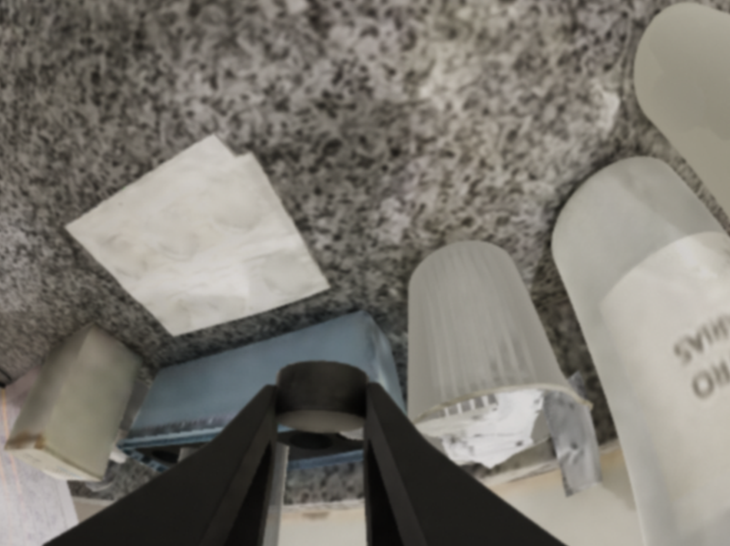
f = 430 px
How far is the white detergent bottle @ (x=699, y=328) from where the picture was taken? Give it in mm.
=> 112 millimetres
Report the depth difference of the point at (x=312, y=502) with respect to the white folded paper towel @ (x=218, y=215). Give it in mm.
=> 38 millimetres
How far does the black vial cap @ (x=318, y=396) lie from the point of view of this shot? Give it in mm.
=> 98 millimetres
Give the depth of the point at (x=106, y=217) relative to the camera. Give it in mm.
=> 193 millimetres
